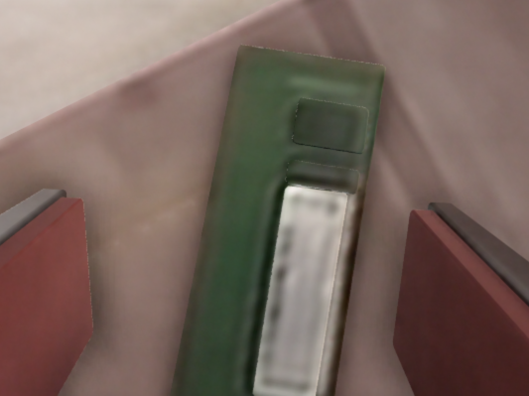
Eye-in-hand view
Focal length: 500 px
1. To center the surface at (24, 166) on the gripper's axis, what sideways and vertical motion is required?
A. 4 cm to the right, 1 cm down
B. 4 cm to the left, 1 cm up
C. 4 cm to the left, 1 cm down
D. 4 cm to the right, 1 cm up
B
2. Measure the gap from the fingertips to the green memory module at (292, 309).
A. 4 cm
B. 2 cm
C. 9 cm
B
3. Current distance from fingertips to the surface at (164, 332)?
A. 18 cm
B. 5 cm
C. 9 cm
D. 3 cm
D
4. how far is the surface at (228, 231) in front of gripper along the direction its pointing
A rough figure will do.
2 cm
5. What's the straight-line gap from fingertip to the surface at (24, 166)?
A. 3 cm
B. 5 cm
B
